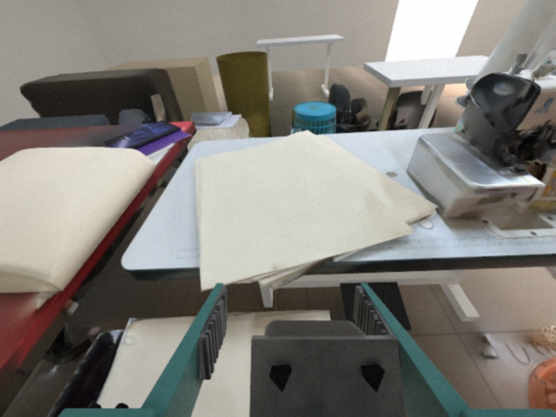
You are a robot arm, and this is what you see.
- As seen in the photo, which lies farther from the camera: the spot at pixel [226, 281] or the purple board located at [173, 140]?
- the purple board located at [173, 140]
- Find the real distance, not the image one, between the cream fabric panel located at [321, 206] and the purple board located at [173, 140].
- ~601 millimeters
- Could you estimate how far the spot at pixel [538, 373] is from the camera?
- ~803 millimeters
- Hey, which is nearer the camera, the spot at pixel [122, 181] or the spot at pixel [485, 83]?
- the spot at pixel [485, 83]
- checking depth order, the spot at pixel [538, 54] or the spot at pixel [517, 138] nearer the camera?
- the spot at pixel [517, 138]
- Estimate the camera's range to the cream fabric panel located at [321, 206].
- ~463 millimeters
- What is the distance between the camera and the spot at pixel [217, 234]?
- ~420 millimeters
